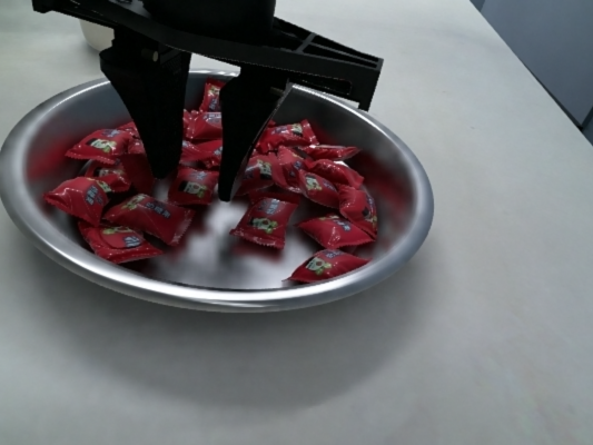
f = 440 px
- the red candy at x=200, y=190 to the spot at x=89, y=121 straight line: 9 centimetres
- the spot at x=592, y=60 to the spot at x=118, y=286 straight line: 113 centimetres
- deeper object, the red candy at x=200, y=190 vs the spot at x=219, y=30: the red candy at x=200, y=190
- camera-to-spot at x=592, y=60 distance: 95 centimetres
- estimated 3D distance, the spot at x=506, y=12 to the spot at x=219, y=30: 165 centimetres
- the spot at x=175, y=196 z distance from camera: 26 centimetres
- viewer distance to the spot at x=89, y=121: 28 centimetres
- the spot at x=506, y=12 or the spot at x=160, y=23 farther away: the spot at x=506, y=12
